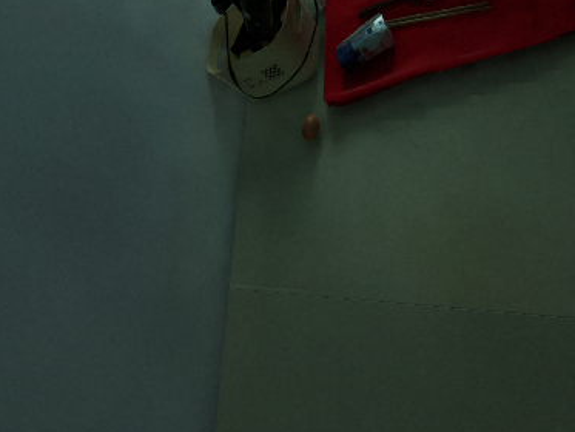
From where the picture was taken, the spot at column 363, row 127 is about 558 millimetres away.
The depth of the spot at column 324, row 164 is 595 millimetres.
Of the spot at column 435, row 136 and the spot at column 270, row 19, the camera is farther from the spot at column 270, row 19.
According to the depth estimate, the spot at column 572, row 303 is 335 millimetres from the camera.
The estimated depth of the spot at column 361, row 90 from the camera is 540 millimetres.
